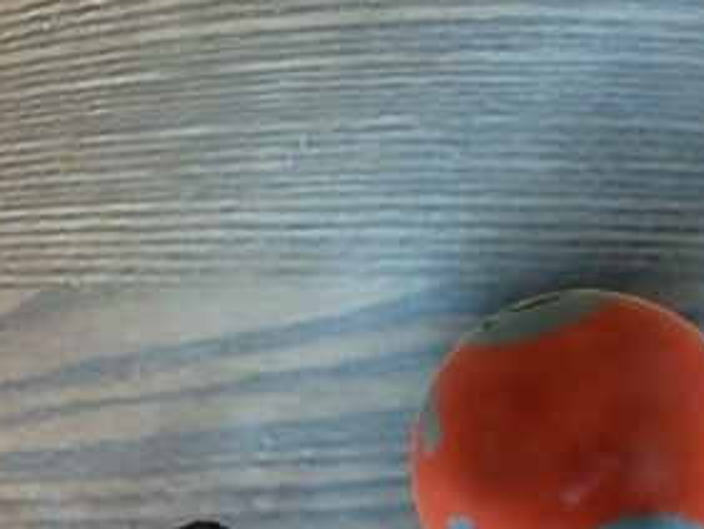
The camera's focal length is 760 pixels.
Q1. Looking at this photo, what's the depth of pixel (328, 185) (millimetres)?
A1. 159 millimeters

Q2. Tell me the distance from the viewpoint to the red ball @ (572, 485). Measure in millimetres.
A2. 93 millimeters

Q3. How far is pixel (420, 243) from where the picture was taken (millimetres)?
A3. 154 millimeters

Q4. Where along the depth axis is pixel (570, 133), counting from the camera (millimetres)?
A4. 143 millimeters

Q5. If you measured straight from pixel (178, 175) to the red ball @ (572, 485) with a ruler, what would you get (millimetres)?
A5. 114 millimeters

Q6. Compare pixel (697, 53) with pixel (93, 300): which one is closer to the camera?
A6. Pixel (697, 53)

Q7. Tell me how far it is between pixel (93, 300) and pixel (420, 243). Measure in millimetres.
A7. 83 millimeters

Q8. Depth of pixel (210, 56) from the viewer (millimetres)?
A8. 164 millimeters

